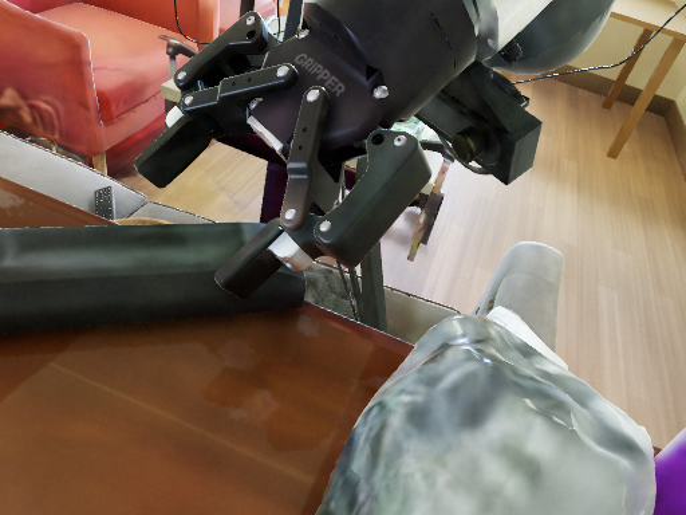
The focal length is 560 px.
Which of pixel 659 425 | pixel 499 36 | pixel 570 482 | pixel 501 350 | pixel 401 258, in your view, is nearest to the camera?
pixel 570 482

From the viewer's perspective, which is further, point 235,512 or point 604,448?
point 235,512

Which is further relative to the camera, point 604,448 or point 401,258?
point 401,258

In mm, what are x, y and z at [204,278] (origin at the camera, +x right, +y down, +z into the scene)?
(-67, 10, 272)

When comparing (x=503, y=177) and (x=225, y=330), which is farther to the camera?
(x=503, y=177)

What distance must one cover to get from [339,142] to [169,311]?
4.51 inches

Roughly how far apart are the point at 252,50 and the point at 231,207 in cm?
192.4

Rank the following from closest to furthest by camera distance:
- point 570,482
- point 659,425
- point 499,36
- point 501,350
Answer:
point 570,482
point 501,350
point 499,36
point 659,425

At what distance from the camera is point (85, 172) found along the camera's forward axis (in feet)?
4.569

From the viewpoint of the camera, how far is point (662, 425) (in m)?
1.791

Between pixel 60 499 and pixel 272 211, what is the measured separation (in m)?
1.102

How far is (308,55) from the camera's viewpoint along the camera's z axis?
275mm

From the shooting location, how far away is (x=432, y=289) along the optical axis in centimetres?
206.3

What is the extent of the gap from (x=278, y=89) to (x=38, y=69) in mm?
1595

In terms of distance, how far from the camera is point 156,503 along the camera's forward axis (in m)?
0.208

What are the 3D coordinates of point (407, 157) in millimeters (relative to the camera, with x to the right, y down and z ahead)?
(26, -41, 229)

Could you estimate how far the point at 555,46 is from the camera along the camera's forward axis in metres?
0.362

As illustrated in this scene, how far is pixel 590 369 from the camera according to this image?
1.918 meters

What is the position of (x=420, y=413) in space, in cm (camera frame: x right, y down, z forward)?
(2.6, 5.2, 18.8)

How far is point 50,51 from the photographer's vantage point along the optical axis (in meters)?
1.526

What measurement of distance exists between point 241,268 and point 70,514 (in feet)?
0.361

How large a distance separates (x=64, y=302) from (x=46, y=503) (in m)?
0.086

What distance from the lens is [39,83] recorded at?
5.220 ft
